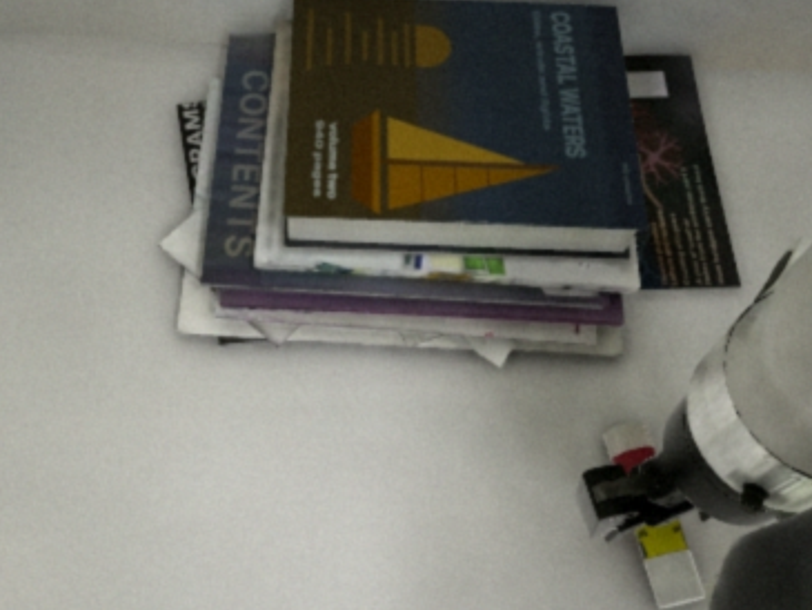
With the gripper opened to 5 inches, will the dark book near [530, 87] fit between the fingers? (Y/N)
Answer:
N
